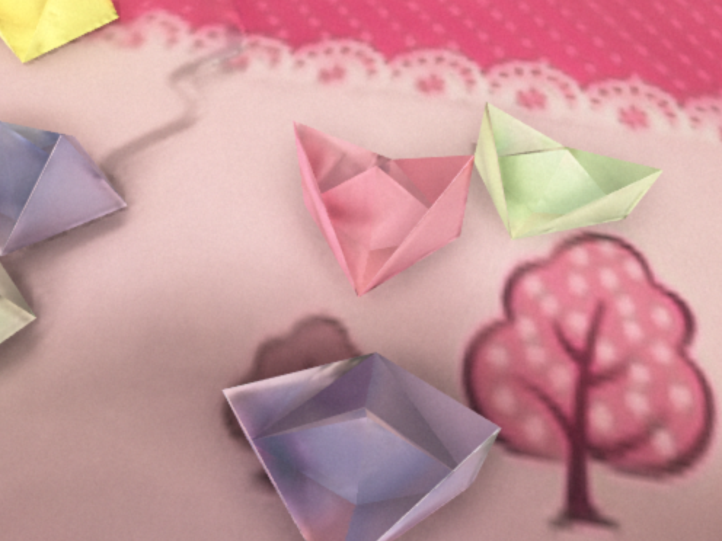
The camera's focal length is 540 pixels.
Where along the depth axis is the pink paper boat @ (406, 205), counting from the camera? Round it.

Looks like 15 cm.

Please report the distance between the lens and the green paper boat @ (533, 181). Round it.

Its depth is about 17 cm.

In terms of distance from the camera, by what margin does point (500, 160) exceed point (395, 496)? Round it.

Approximately 6 cm.

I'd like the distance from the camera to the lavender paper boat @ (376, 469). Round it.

Maybe 12 cm.

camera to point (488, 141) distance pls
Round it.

The depth is 17 cm.

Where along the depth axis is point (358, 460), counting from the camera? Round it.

It's about 11 cm away.

